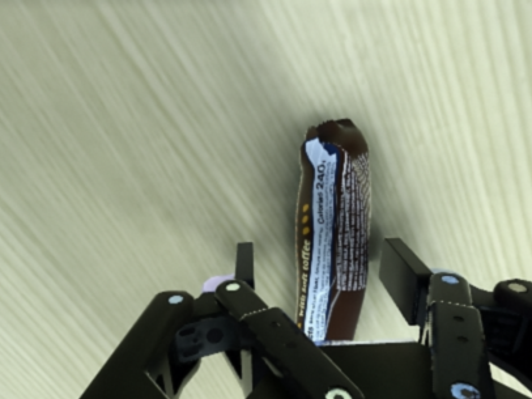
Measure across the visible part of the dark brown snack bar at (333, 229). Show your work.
Actual span ≈ 3.1 cm
Opposite edges: (295, 229), (369, 229)
Span in pixels = 369 - 295 = 74 px
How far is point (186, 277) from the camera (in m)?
0.186
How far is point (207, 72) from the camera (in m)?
0.149
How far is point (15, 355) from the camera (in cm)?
20.6
